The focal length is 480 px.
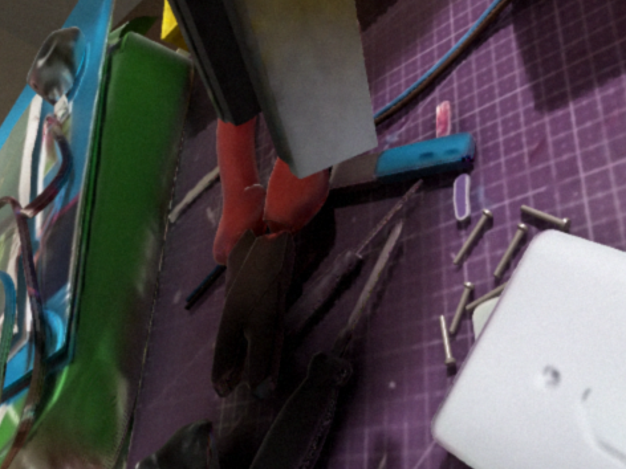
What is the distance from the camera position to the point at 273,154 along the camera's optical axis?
1.029ft

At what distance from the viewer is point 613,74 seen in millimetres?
159

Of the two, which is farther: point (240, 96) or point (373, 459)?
point (373, 459)

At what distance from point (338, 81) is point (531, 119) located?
0.344 ft

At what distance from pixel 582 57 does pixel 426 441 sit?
15.5 centimetres

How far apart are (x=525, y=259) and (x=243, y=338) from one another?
0.443ft

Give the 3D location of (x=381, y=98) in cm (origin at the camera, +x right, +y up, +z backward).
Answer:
(3.9, 6.7, -25.6)

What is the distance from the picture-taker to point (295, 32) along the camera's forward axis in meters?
0.102

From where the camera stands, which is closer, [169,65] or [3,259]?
[3,259]

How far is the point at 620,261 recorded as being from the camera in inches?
4.51

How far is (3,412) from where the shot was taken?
311 mm

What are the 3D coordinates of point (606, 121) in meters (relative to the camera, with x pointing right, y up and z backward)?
(0.103, 0.041, -0.154)

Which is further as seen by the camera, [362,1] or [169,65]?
[169,65]

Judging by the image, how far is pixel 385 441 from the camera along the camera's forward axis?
6.82 inches

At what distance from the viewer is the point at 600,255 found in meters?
0.120

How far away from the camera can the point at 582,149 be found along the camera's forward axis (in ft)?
0.514

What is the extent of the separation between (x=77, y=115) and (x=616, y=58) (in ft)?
1.167
